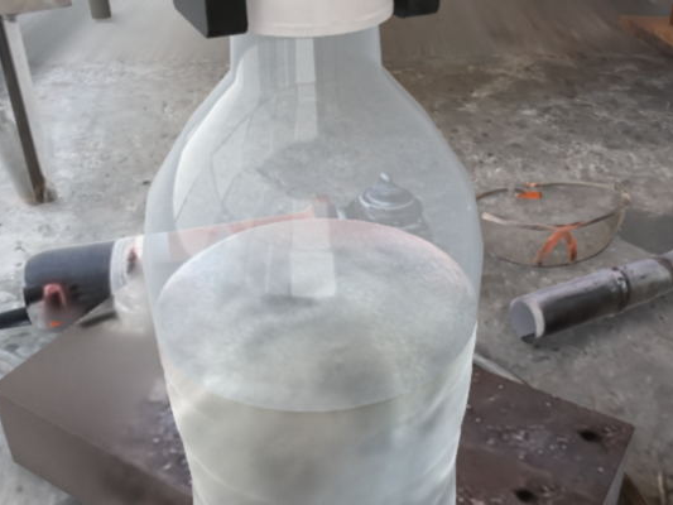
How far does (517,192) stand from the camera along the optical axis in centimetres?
66.9

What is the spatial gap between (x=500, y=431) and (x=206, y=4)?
1.017 ft

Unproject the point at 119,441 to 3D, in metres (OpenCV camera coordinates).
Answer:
(-0.106, 0.092, 0.381)

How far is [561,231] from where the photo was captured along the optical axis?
23.06 inches

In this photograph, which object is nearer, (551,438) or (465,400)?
(465,400)

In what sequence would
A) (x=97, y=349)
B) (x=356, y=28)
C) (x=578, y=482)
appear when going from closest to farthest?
(x=356, y=28), (x=578, y=482), (x=97, y=349)

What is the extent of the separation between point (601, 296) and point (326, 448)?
0.417 metres

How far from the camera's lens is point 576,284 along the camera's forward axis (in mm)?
527

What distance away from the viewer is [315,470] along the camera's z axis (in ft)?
0.499

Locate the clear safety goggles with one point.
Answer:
[563, 237]

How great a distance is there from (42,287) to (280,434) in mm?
399

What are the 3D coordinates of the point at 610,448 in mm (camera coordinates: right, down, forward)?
(133, 95, 371)

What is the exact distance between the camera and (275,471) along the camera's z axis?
0.153 metres

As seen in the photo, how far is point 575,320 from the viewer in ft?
1.702

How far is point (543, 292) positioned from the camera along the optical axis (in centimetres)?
52.1

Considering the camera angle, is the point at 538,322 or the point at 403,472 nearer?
the point at 403,472

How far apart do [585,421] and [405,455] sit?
25.9 centimetres

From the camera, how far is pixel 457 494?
1.148ft
